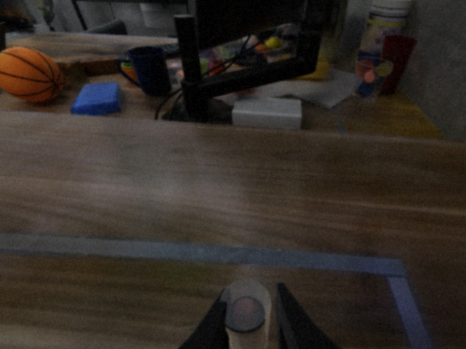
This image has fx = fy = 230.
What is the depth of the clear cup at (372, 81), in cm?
59.0
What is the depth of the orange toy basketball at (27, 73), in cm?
52.4
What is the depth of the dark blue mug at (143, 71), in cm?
55.4
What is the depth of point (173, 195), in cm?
30.7
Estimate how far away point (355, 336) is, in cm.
19.8
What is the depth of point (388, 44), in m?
0.62
